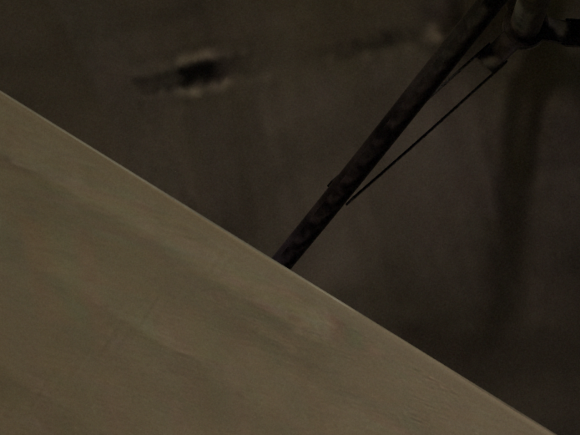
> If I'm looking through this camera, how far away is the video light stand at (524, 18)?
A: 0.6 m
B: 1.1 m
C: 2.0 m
C
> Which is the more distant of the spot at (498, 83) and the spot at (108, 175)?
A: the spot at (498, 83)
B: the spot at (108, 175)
A
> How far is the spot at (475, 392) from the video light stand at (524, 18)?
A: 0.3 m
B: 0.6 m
B
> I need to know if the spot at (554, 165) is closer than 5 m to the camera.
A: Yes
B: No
A
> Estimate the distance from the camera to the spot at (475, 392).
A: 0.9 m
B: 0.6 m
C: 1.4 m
C
